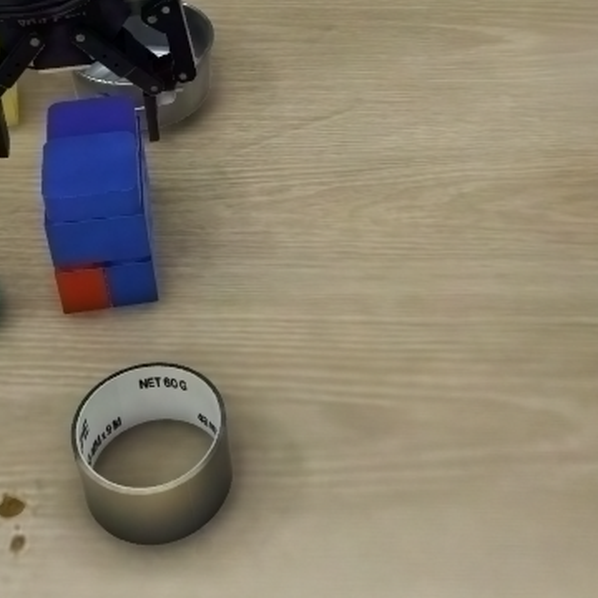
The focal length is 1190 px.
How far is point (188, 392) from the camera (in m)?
0.695
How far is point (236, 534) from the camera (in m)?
0.657
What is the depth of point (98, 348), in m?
0.764
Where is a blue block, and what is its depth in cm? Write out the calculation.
Position in the image: (92, 223)
Opposite edges: (88, 134), (101, 262)
Apparent span = √((101 - 88)² + (262 - 134)²) = 129 px
Physical span ≈ 8.3 cm
Depth = focal length × physical span / apparent span = 1190 × 8.3 / 129 = 76.6 cm
